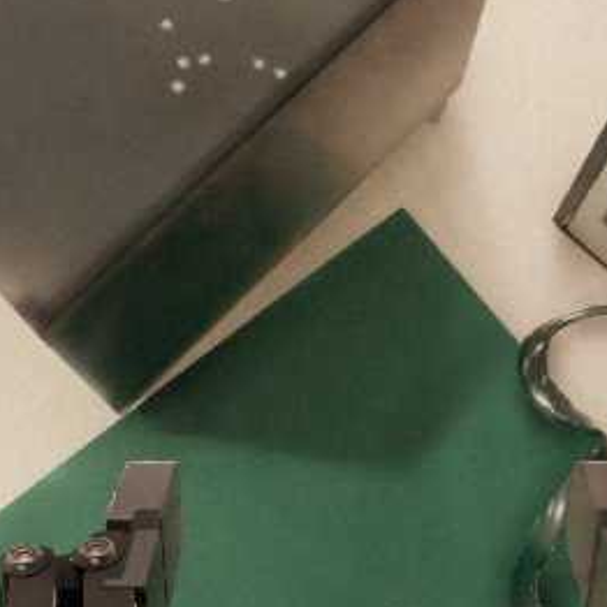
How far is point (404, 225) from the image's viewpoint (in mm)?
406

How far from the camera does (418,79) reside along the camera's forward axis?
1.216ft

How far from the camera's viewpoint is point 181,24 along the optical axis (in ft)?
0.966

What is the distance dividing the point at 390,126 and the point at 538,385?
3.87 inches

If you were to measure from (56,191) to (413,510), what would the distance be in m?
0.164

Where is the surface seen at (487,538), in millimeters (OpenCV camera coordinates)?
(60, 77, 371)

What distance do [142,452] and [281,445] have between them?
0.149 ft

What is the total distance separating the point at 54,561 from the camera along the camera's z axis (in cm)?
16.1

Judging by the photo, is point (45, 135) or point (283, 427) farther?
point (283, 427)

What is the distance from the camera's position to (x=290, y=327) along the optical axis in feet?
1.290

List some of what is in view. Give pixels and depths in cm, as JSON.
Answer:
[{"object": "dark grey metallic box", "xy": [251, 72], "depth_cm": 29.1}]

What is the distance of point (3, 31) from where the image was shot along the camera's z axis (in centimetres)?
29.0

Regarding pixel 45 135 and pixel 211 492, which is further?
pixel 211 492

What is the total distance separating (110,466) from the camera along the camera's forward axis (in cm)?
37.7

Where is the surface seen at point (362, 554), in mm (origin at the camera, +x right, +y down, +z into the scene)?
(19, 81, 368)

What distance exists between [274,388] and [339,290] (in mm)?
41

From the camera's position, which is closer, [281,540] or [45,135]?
[45,135]

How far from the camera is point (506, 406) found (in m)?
0.385
